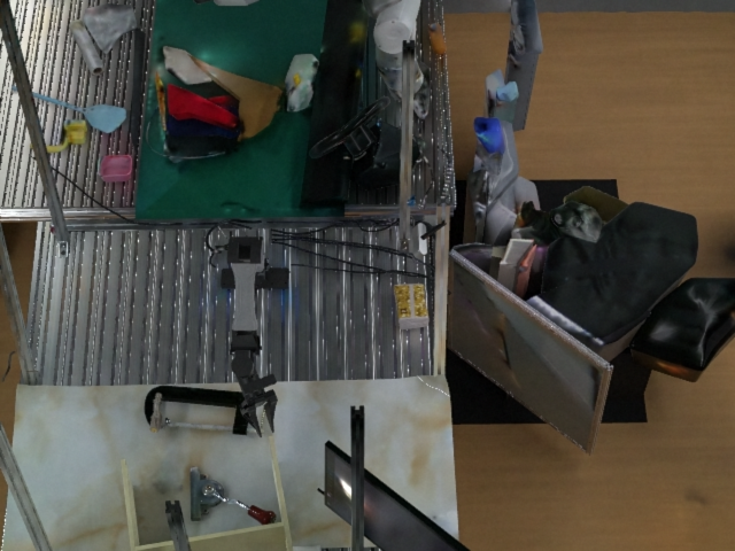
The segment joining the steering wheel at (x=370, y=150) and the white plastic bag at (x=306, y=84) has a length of 1.3 feet.
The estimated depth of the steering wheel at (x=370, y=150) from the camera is 15.2 feet.
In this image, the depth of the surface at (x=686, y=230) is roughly 15.9 feet.
